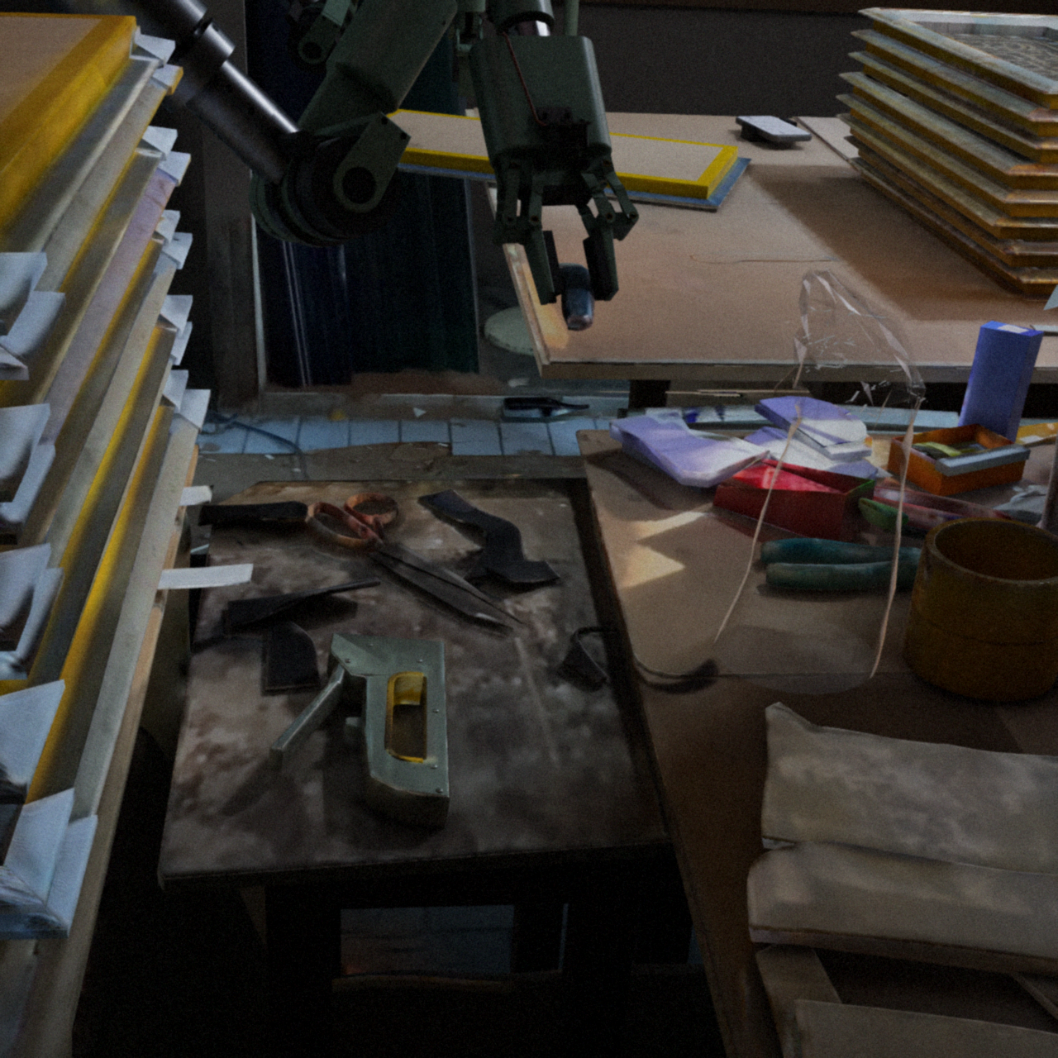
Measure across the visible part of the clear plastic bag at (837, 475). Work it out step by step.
Real size ≈ 23.6 cm
Endpoints: (787, 692), (877, 305)
Apparent size = √((877 - 787)² + (692 - 305)²) = 397 px
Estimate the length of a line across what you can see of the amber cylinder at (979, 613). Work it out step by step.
Real size ≈ 11.4 cm
Endpoints: (979, 517), (979, 699)
Apparent size = 699 - 517 = 182 px
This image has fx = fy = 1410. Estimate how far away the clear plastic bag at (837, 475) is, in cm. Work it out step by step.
Distance = focal length × real size / apparent size = 1410 × 23.6 / 397 = 83.8 cm
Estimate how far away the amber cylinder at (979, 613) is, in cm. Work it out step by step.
Distance = focal length × real size / apparent size = 1410 × 11.4 / 182 = 88.3 cm
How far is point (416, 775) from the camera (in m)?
0.74
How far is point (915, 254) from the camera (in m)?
1.56
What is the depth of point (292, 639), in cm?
88.3
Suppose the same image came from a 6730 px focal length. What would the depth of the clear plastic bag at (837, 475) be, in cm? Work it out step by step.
Distance = focal length × real size / apparent size = 6730 × 23.6 / 397 = 400.1 cm
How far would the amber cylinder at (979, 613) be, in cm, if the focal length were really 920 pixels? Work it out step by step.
Distance = focal length × real size / apparent size = 920 × 11.4 / 182 = 57.6 cm
